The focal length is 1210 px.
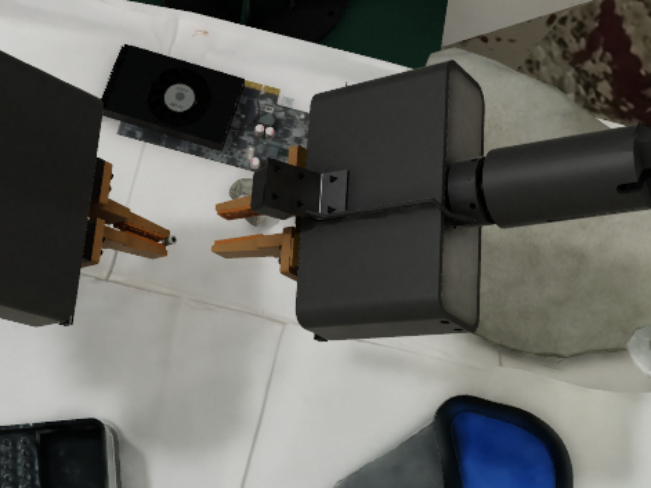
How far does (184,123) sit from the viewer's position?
0.885m

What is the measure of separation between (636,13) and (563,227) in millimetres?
1080

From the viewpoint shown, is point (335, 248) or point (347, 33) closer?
point (335, 248)

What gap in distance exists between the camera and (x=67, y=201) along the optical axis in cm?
68.7

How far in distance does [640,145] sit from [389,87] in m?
0.146

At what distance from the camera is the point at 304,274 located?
65.6 centimetres

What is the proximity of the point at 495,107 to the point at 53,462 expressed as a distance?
40.6 centimetres

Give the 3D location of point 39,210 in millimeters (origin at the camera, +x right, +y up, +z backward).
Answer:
(-160, 19, -672)

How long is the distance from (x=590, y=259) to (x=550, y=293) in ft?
0.131

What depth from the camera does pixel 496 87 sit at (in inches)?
35.77

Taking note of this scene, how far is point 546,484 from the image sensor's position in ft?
2.699

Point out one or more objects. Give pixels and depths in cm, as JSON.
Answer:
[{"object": "black fan heatsink cover", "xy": [144, 82], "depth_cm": 88.9}, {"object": "graphics card board", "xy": [238, 149], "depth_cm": 89.5}]

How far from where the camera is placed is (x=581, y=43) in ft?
6.019

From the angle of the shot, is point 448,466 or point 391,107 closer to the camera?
point 391,107

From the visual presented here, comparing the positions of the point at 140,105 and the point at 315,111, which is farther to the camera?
the point at 140,105

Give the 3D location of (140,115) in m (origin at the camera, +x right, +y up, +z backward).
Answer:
(-0.135, 0.094, -0.881)

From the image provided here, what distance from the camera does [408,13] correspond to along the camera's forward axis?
1.566 meters

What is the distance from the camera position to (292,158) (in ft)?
2.266
